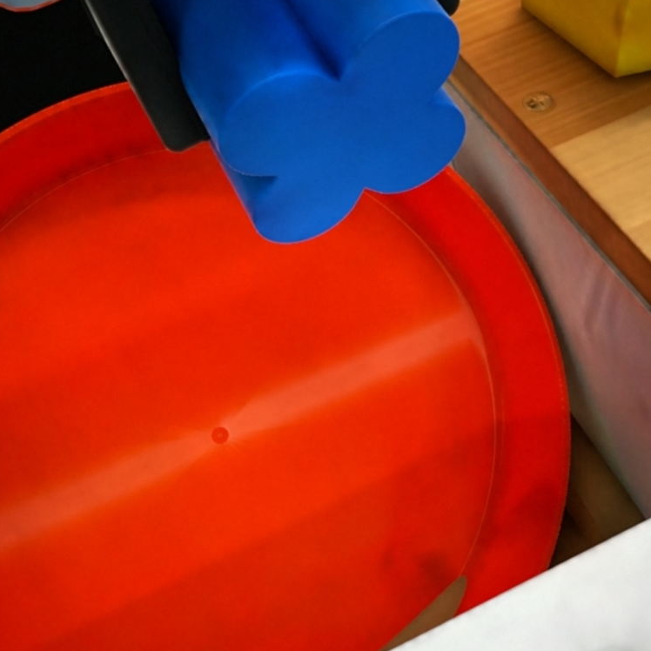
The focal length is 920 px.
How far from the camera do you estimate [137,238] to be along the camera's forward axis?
24.3 cm

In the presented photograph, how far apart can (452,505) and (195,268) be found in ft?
0.317

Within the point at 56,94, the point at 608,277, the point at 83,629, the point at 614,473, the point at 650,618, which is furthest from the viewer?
the point at 56,94

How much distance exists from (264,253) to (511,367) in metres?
0.076

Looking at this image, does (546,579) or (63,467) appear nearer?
(546,579)

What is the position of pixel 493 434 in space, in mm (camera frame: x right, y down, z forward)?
(48, 31, 260)

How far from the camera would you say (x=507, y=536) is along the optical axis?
0.827ft

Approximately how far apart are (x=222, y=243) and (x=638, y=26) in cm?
11.6

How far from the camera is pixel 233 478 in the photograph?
244 millimetres

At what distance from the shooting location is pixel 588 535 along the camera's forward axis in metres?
0.254

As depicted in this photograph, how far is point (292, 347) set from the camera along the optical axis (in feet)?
0.819

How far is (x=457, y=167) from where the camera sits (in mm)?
270

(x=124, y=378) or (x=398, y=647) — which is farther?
(x=124, y=378)

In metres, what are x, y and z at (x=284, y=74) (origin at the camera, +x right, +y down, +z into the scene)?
(-0.005, -0.031, 0.115)

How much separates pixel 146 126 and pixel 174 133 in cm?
11.3

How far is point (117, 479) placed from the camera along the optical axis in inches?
9.38

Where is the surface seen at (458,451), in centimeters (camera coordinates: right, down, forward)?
(3.7, 3.5, 25.8)

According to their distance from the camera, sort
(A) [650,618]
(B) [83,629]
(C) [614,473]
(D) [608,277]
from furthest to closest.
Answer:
1. (C) [614,473]
2. (B) [83,629]
3. (D) [608,277]
4. (A) [650,618]

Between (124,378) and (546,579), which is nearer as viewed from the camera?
(546,579)

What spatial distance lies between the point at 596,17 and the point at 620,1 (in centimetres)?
1.1

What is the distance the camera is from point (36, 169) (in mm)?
233

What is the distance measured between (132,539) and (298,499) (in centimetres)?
4.5

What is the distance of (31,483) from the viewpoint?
234 mm
